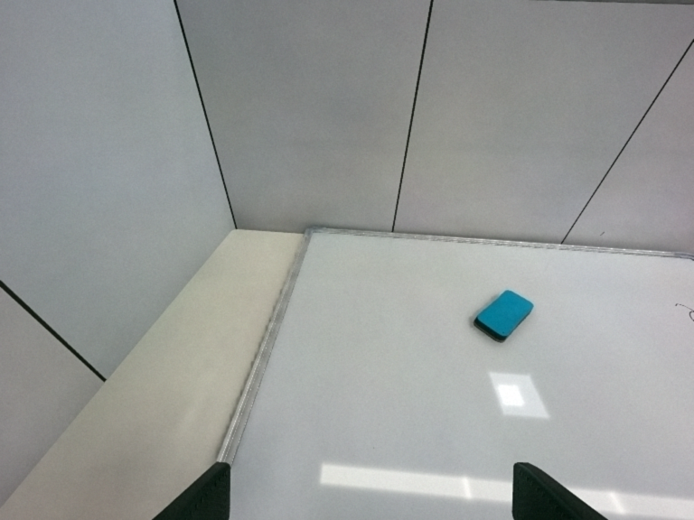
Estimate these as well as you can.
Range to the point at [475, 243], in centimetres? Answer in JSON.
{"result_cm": 61.9}

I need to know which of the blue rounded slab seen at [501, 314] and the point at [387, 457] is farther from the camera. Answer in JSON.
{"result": "blue rounded slab seen at [501, 314]"}

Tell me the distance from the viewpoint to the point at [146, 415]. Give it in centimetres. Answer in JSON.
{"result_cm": 32.3}

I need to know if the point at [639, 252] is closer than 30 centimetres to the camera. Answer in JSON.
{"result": false}

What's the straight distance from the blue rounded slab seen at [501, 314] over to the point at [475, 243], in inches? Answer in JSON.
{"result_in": 9.2}

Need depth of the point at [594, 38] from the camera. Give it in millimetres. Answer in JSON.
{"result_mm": 409}

